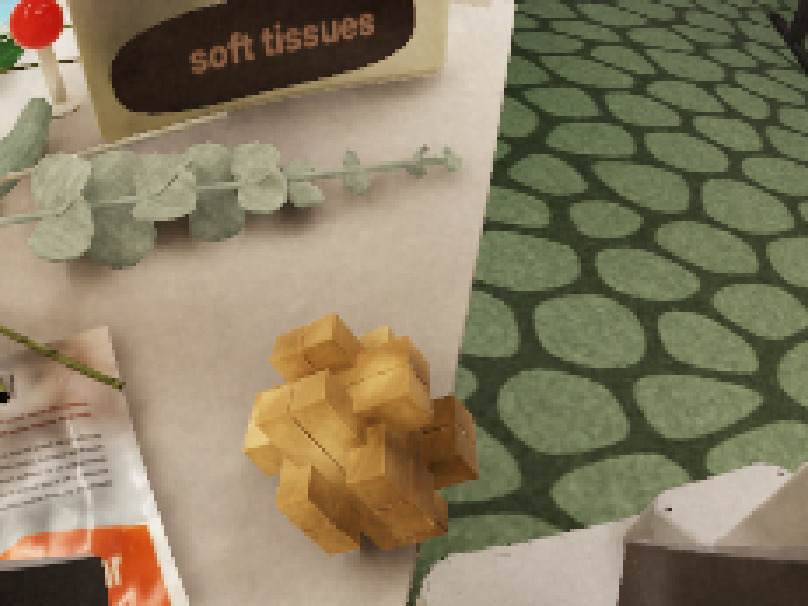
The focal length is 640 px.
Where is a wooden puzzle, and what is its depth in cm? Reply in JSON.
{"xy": [362, 436], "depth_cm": 14.2}
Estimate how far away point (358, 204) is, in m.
0.270
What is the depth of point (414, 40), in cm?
32.2
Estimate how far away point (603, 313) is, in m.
1.347
